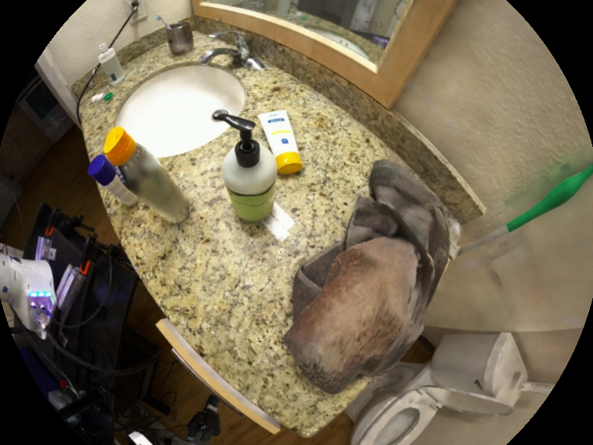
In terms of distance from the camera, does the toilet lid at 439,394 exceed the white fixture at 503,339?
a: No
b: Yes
b
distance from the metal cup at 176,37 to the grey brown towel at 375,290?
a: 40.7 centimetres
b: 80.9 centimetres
b
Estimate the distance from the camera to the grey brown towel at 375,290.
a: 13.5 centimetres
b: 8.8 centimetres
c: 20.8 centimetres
c
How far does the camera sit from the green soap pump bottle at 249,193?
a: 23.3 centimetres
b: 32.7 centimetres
a
